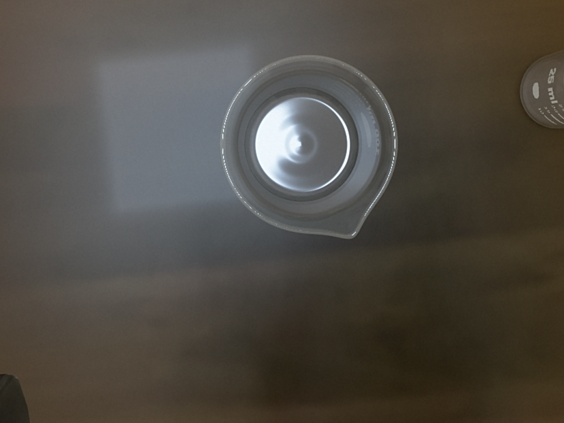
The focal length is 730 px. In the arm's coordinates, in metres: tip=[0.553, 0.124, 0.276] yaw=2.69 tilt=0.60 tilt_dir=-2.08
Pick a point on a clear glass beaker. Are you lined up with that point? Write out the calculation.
Clear glass beaker: pixel (314, 147)
Going straight down, the gripper lands at: (284, 230)
Gap right in the picture ≈ 0.011 m
Gap up in the picture ≈ 0.037 m
Picture right, in the arm's axes = (cos(yaw), sin(yaw)) = (cos(2.69), sin(2.69)) = (-0.900, 0.436)
Picture up, in the arm's axes = (-sin(yaw), cos(yaw)) = (-0.436, -0.900)
Move = gap right · picture right + gap up · picture up = 0.011 · (-0.900, 0.436) + 0.037 · (-0.436, -0.900) = (-0.026, -0.029) m
Goal = tip + move = (0.553, 0.124) + (-0.026, -0.029) = (0.527, 0.095) m
Length of the move = √((-0.026)² + (-0.029)²) = 0.039 m
Lined up (within 0.02 m)? 0.039 ≥ 0.02, so no
